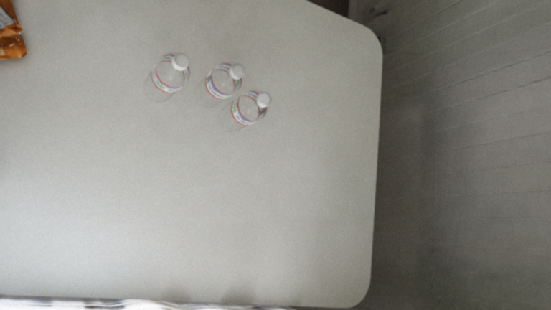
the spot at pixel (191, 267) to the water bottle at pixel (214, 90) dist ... 38cm.
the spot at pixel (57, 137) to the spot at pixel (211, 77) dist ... 32cm.
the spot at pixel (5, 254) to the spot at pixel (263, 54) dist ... 69cm.
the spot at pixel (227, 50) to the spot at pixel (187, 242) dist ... 46cm.
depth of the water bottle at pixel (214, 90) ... 82cm.
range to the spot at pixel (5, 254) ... 72cm.
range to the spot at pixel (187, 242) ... 88cm.
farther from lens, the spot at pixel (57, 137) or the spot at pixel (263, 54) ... The spot at pixel (263, 54).
